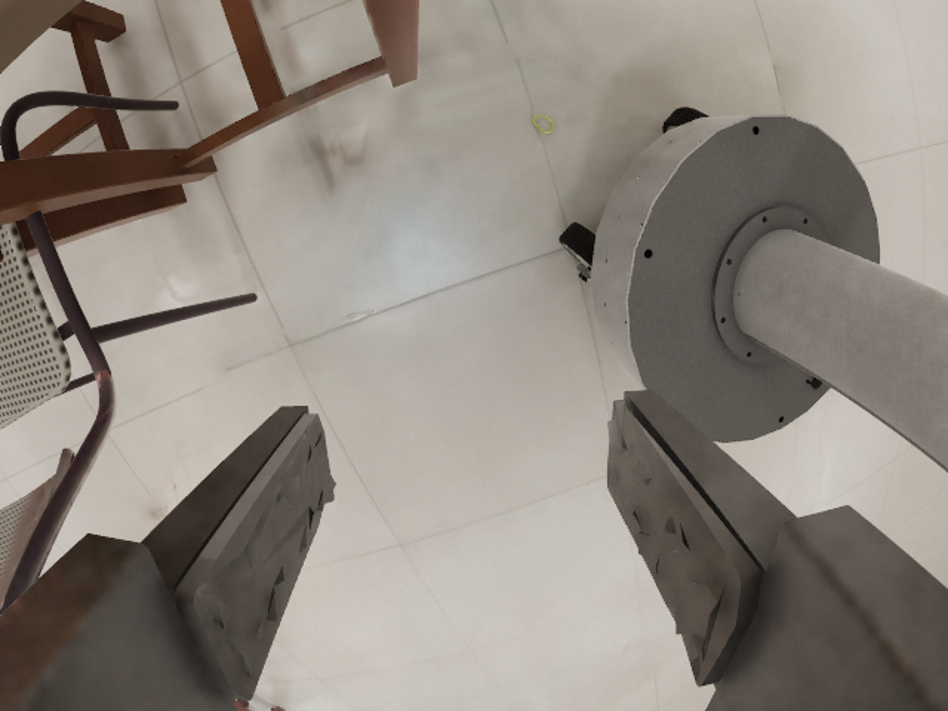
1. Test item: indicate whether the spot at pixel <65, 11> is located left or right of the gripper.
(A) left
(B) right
A
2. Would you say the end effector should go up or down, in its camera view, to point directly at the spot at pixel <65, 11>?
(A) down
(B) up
B
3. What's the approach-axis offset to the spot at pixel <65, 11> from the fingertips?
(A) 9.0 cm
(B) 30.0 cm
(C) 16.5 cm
A
